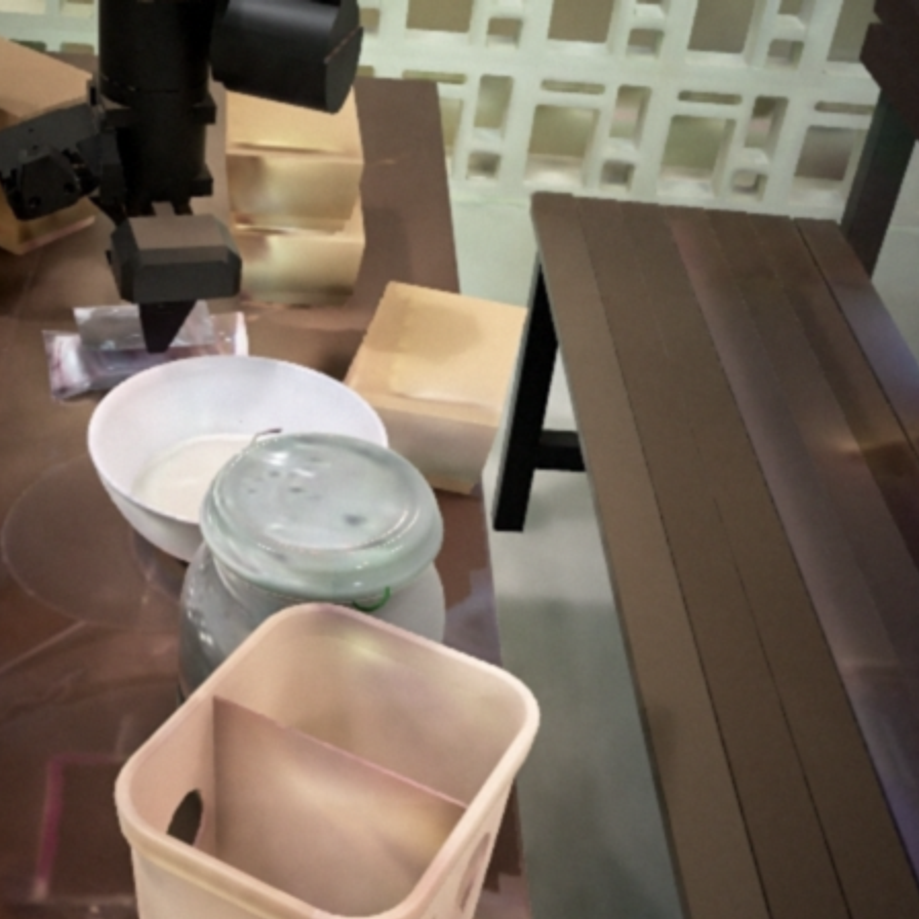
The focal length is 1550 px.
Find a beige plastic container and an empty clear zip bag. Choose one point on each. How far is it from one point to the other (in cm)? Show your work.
Beige plastic container: pixel (329, 807), depth ≈ 49.9 cm
Empty clear zip bag: pixel (91, 323), depth ≈ 89.0 cm
Offset across the image ≈ 24.0 cm
Depth offset = 89.0 − 49.9 = 39.1 cm
Straight-line distance = √(offset across the image² + depth offset²) = √(24.0² + 39.1²) = 45.9 cm
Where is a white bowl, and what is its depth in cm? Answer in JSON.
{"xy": [292, 403], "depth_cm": 81.2}
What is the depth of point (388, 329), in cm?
85.8
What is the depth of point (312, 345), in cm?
93.5
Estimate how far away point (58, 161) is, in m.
0.773
